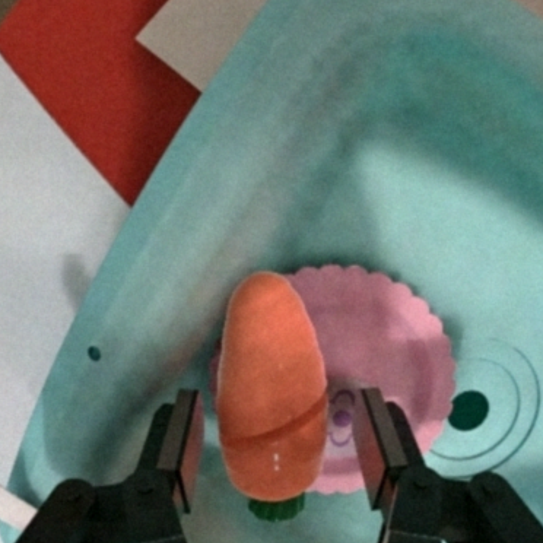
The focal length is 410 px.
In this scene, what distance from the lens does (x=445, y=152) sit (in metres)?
0.131

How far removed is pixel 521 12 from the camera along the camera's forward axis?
0.071 metres

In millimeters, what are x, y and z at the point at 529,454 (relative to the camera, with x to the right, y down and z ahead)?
(106, 78, 135)

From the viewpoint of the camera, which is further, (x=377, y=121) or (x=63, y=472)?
(x=377, y=121)

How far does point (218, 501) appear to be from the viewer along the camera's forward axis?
0.467ft

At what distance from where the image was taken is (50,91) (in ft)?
0.734

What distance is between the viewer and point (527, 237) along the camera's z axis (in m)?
0.128

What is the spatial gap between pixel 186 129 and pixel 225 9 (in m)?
0.147

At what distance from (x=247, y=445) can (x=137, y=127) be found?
0.584ft

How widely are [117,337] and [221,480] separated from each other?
9.2 centimetres

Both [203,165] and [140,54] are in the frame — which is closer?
[203,165]

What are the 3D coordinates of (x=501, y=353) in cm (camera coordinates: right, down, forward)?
(8.7, 3.3, 13.7)

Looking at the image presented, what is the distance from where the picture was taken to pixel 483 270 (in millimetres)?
134

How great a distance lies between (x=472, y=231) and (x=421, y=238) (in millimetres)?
19

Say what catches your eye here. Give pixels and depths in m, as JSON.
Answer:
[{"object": "orange carrot", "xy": [259, 356], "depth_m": 0.115}]

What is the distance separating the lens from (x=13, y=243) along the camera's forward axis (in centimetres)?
23.5

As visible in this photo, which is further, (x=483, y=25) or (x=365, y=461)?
(x=365, y=461)

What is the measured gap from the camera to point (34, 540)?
69mm
